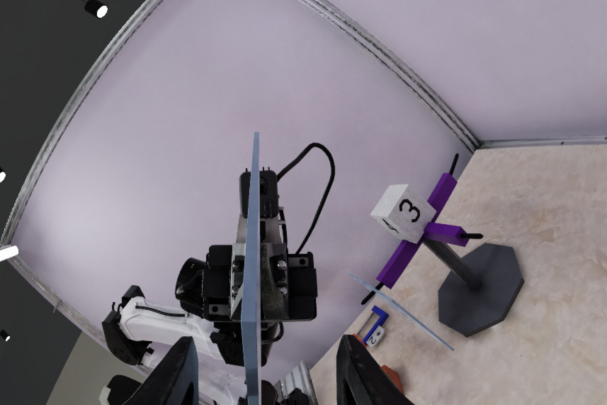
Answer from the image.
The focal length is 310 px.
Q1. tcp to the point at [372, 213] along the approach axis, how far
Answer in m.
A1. About 0.295 metres

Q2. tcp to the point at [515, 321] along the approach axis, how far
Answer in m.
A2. About 0.138 metres

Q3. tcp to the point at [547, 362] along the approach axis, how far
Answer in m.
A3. About 0.053 metres

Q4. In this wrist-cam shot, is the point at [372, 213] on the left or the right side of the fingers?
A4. Right

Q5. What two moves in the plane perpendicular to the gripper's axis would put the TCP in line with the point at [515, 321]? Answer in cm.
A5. 34.4 centimetres right; 19.1 centimetres down

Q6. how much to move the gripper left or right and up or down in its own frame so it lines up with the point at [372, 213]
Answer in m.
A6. 0.147 metres right; 0.105 metres down

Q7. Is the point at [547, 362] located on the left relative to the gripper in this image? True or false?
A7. False

